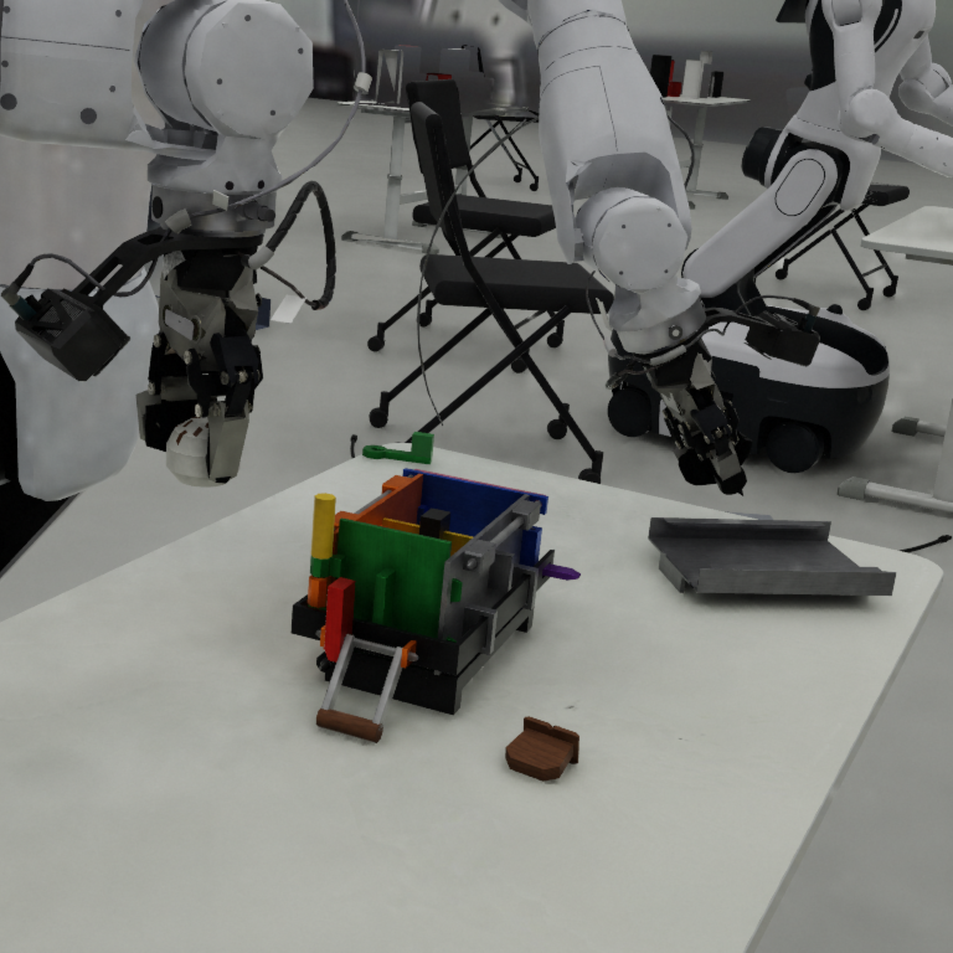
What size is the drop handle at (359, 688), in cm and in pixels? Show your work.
Real span ≈ 6.5 cm
Edges: (346, 734), (374, 642)
Apparent span = √((374 - 346)² + (734 - 642)²) = 96 px
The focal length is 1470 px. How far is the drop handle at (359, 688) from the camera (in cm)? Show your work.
Depth = focal length · real span / apparent span = 1470 · 6.5 / 96 = 99.5 cm
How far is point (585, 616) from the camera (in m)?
1.211
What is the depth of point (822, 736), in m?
1.032
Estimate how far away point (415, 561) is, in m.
1.012
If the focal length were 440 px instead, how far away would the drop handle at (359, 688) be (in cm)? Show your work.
Depth = focal length · real span / apparent span = 440 · 6.5 / 96 = 29.8 cm
